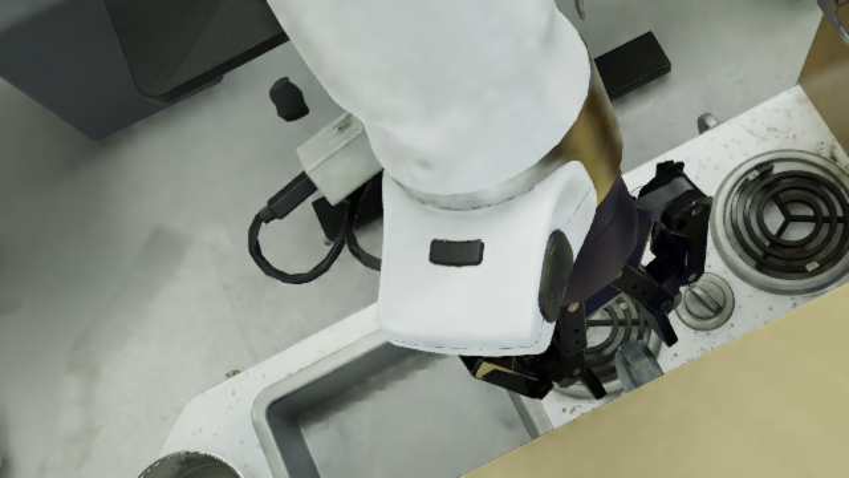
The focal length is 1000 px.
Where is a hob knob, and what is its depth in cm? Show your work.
Pixel: (710, 294)
Opposite edges: (684, 300), (725, 300)
Size in pixels = 725 - 684 = 41 px
True size ≈ 3.6 cm
Depth = focal length × true size / size in pixels = 1000 × 3.6 / 41 = 87.8 cm
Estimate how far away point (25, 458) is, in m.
1.61
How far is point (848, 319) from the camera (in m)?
0.48
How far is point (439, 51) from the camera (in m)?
0.30
